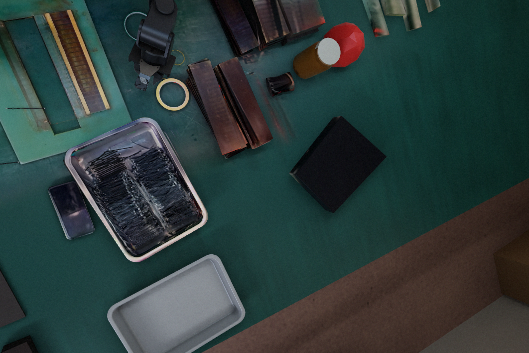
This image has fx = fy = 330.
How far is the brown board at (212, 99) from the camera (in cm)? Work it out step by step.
Real span ≈ 26.9 cm
Edges: (199, 62), (231, 151)
Span in pixels = √((231 - 199)² + (151 - 62)²) = 95 px
Distance from the camera = focal length × real span / span in pixels = 330 × 26.9 / 95 = 93.4 cm
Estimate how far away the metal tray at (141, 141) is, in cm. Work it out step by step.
Real span ≈ 36.9 cm
Edges: (104, 133), (168, 245)
Span in pixels = √((168 - 104)² + (245 - 133)²) = 129 px
Distance from the camera = focal length × real span / span in pixels = 330 × 36.9 / 129 = 94.4 cm
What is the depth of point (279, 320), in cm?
208.9
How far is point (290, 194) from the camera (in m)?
1.189
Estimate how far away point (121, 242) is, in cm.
95.2
